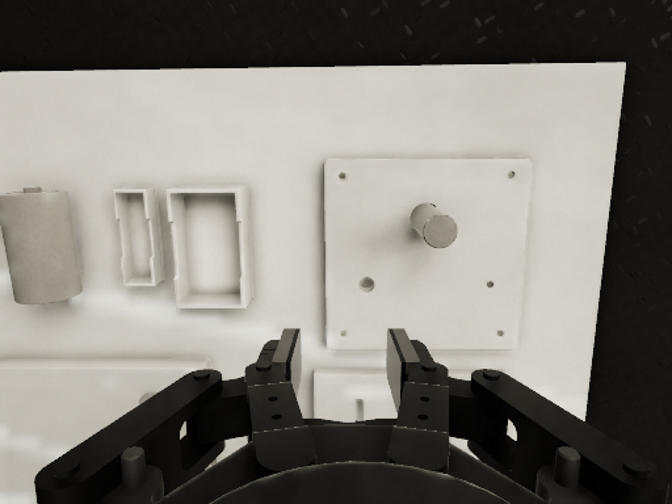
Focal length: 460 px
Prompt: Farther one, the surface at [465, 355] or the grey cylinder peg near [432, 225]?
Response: surface at [465, 355]

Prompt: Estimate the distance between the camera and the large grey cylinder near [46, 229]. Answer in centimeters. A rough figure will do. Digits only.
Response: 24

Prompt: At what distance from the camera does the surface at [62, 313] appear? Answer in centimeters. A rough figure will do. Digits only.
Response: 28

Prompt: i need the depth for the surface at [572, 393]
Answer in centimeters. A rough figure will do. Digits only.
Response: 28

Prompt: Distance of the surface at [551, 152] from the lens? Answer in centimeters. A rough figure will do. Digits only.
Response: 25

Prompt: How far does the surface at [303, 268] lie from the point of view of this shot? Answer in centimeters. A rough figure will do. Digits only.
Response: 27

